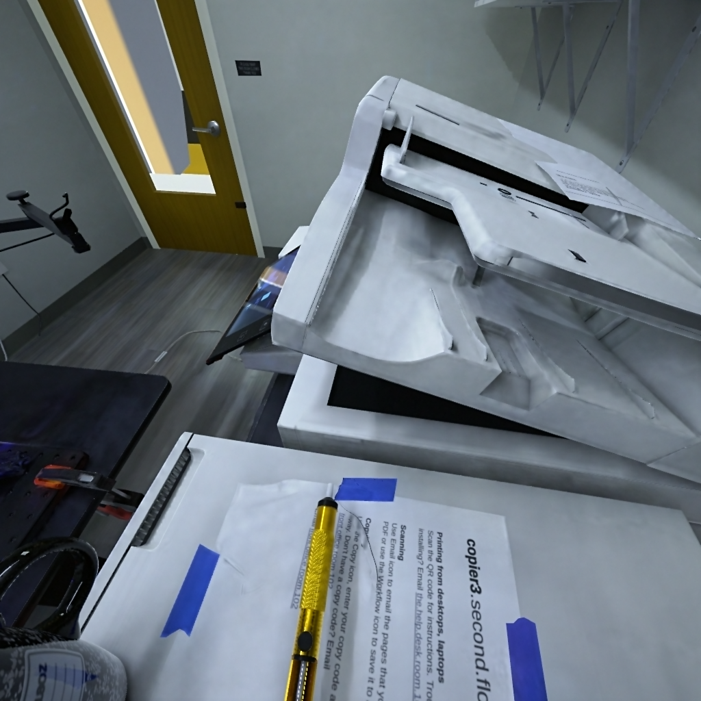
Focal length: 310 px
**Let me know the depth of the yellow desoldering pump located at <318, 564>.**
Maybe 24.8 centimetres.

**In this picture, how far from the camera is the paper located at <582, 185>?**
Approximately 39.2 centimetres.

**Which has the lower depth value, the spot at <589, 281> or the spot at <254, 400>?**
The spot at <589, 281> is the nearer one.

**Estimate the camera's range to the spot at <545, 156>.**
I'd say 45.3 centimetres.

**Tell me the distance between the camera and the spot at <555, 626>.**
25.5 centimetres, roughly.

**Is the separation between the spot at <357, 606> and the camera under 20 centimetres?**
no

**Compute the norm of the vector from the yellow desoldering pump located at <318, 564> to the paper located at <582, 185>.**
I'd say 51.9 centimetres.

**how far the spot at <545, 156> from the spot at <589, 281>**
Somewhere around 35.1 centimetres.

